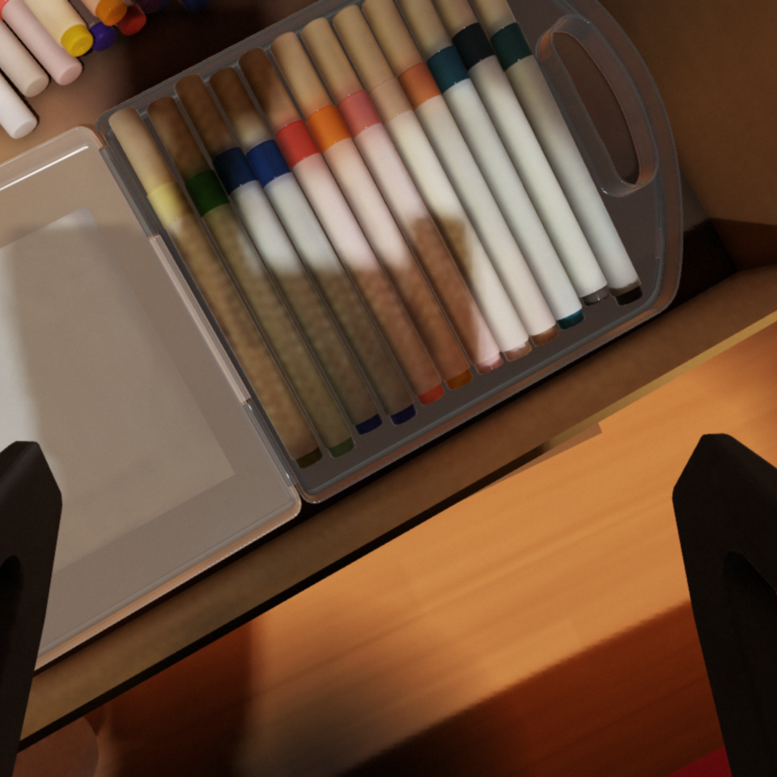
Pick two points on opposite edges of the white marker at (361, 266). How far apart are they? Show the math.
True span: about 12.6 cm
Endpoints: (247, 51), (433, 401)
Apparent span = sqrt((433 - 247)^2 + (401 - 51)^2) = 396 px
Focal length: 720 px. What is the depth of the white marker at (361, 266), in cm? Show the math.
Distance from the camera = focal length * true span / apparent span = 720 * 12.6 / 396 = 22.9 cm
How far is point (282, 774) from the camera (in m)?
0.717
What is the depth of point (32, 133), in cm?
23.3
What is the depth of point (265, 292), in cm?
23.1
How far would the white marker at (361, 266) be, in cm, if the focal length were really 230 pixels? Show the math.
Distance from the camera = focal length * true span / apparent span = 230 * 12.6 / 396 = 7.3 cm
